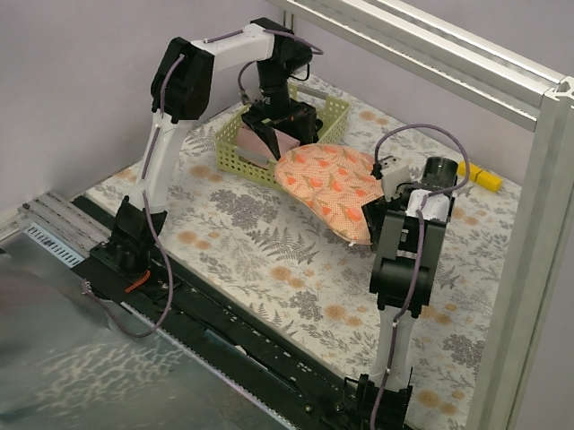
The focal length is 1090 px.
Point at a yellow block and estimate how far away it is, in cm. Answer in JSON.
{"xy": [492, 186], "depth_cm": 238.1}
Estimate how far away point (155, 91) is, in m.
1.998
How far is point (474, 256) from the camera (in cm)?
222.5
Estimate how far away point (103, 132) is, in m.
2.368
